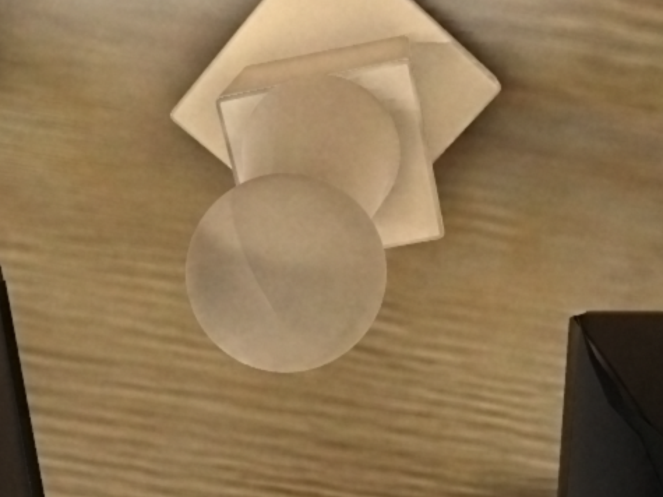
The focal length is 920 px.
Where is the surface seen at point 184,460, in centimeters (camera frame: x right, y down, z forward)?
(-3.3, 4.7, 20.8)

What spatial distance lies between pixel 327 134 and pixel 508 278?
83mm

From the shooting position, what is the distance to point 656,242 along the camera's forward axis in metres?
0.184

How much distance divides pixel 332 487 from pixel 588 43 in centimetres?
11.2

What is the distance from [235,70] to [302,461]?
3.53 inches

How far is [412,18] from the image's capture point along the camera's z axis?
163 millimetres

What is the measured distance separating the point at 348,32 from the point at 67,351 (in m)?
0.092

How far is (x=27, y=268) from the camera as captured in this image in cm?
19.4

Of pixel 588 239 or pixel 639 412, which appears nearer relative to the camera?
pixel 639 412

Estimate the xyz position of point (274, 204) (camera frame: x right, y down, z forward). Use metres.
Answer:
(-0.005, -0.004, 0.087)

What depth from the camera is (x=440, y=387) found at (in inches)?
7.81

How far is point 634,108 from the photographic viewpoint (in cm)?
17.5

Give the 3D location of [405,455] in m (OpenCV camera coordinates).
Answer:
(0.017, 0.046, 0.205)

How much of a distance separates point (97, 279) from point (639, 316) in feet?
0.476

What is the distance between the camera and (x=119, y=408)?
205mm

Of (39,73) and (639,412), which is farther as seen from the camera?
(39,73)

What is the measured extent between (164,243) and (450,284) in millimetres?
60

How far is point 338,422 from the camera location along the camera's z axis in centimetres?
20.3

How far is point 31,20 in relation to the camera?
177 mm

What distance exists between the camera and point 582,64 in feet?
0.567
